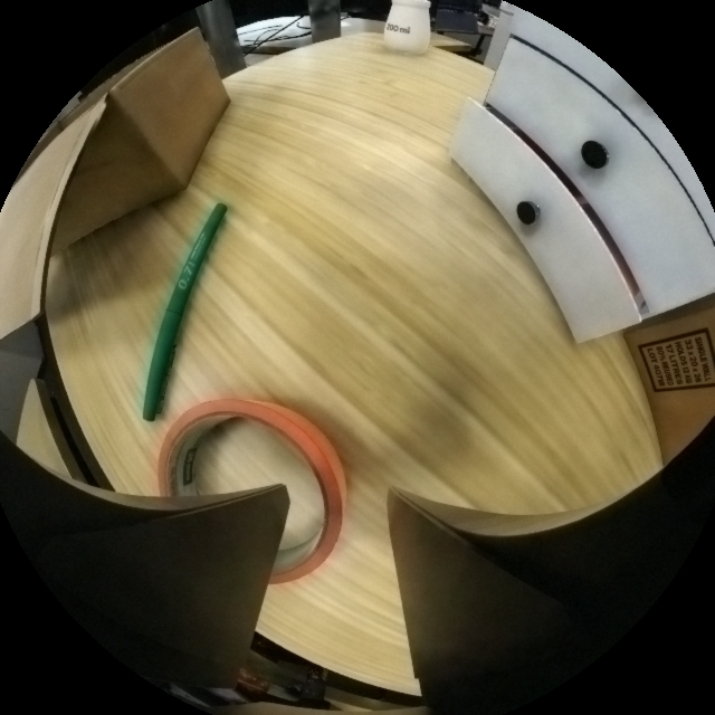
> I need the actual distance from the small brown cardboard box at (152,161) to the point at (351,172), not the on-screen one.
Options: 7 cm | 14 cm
14 cm
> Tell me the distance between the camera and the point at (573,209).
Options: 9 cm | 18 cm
9 cm
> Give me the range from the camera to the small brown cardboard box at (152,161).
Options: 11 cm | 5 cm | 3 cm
11 cm
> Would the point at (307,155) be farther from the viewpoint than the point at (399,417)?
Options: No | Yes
Yes
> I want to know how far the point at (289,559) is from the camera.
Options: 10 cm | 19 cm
10 cm
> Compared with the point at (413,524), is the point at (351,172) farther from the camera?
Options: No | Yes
Yes
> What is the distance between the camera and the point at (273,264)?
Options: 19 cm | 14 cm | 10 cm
14 cm
